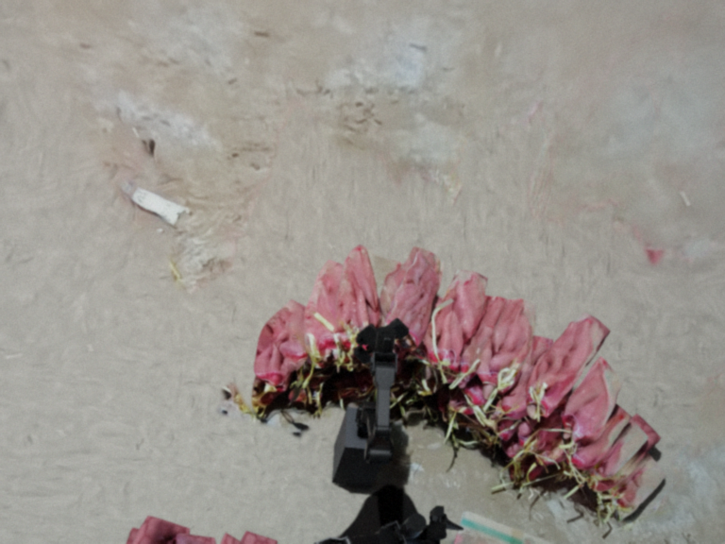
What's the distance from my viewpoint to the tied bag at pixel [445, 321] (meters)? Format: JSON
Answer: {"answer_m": 4.22}
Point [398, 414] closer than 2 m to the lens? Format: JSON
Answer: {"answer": false}
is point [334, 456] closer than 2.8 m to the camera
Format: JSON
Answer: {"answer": false}
